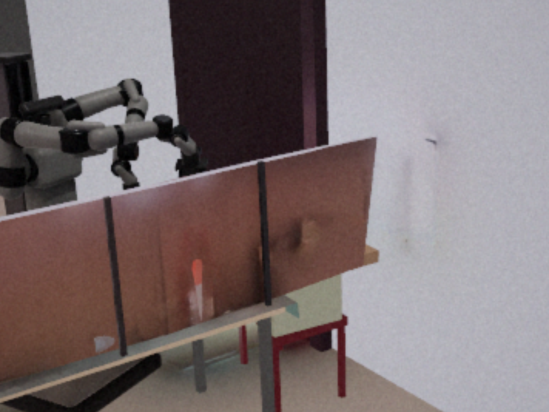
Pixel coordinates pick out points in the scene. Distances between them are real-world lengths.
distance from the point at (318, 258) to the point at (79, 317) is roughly 0.79 m
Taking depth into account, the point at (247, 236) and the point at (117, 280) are 0.43 m apart.
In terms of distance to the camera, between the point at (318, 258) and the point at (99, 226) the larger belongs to the point at (318, 258).
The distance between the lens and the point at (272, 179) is 2.30 m.
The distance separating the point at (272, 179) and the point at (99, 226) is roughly 0.54 m.
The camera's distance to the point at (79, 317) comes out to 2.04 m.
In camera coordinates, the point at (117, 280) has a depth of 2.02 m.
